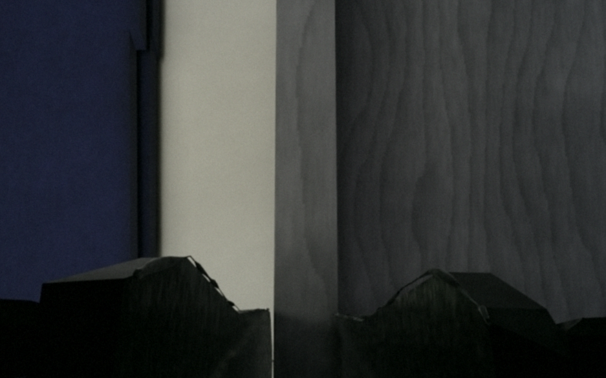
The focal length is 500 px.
- How far away from the viewer does the point at column 123, row 113 sit? No need to be exact.
- 6 inches
- distance from camera to the point at column 117, row 6? No need to be exact.
- 6 inches
- What distance is the point at column 260, row 273 from the camera at? No need to be exact.
- 6 inches
- which is deeper the point at column 368, row 150 or the point at column 207, row 50
- The point at column 207, row 50
- Estimate the distance from the camera to the point at column 403, row 165. No need to be exact.
- 4 inches
- Kindly provide the distance between the point at column 123, row 113 and the point at column 368, row 150. No need to be exact.
- 3 inches
- The point at column 312, row 291 is how far from the point at column 403, row 165? No need to be exact.
- 2 inches
